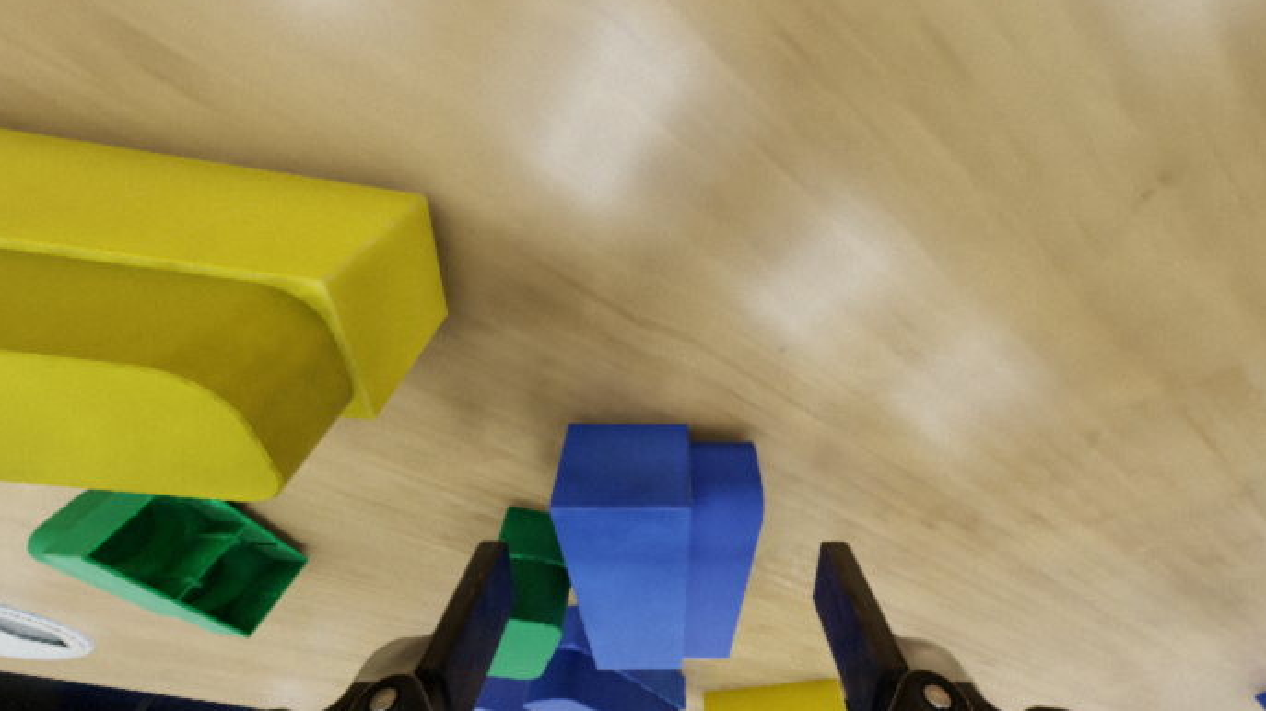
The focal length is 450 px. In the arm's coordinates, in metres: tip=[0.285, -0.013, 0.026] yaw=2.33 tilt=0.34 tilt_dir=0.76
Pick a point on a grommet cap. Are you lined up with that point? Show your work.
Grommet cap: pixel (30, 645)
Where the gripper would land: (666, 474)
Error right in the picture ≈ -0.369 m
Error up in the picture ≈ -0.157 m
Picture right, in the arm's axes = (cos(yaw), sin(yaw)) = (cos(2.33), sin(2.33)) = (-0.688, 0.725)
Picture up, in the arm's axes = (-sin(yaw), cos(yaw)) = (-0.725, -0.688)
Move = error right * picture right + error up * picture up = -0.369 * (-0.688, 0.725) + (-0.157) * (-0.725, -0.688) = (0.368, -0.160) m
Goal = tip + move = (0.285, -0.013) + (0.368, -0.160) = (0.653, -0.173) m
Length of the move = sqrt(0.368^2 + (-0.160)^2) = 0.401 m
Lined up (within 0.02 m)? 0.401 >= 0.02, so no
